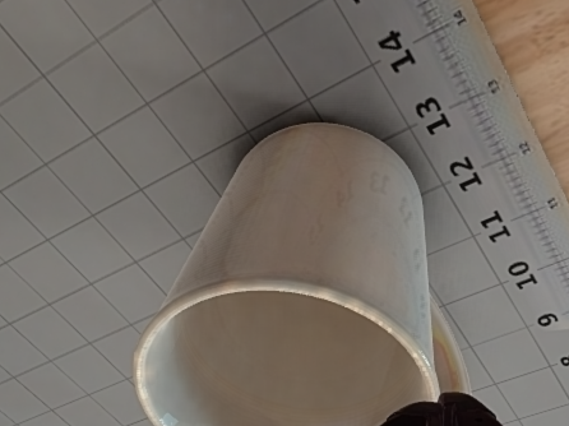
<question>how should the end effector move to reach the spot at pixel [475, 22], relative to itself
Reply in plain English.</question>
<answer>For the jaws to reach the spot at pixel [475, 22], they need to travel 30 mm right, 75 mm up and 96 mm forward.</answer>
<question>Before grasping the white mug, does the gripper need to go left?</question>
<answer>yes</answer>
<question>gripper pushed 150 mm where it points... still short of the white mug?</question>
<answer>no</answer>
